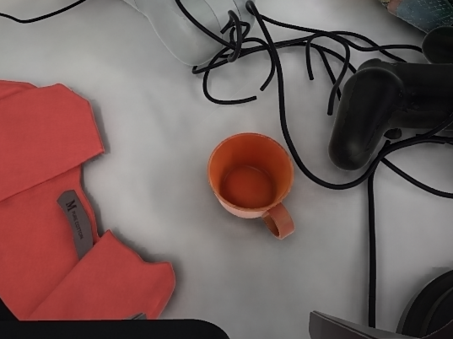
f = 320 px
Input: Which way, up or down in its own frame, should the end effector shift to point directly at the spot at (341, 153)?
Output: up
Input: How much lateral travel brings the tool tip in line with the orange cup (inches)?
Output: right by 1.3 inches
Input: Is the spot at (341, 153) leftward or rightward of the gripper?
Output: right
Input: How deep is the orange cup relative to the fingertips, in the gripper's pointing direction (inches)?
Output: 5.2 inches
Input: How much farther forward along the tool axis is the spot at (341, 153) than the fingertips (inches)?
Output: 4.8 inches
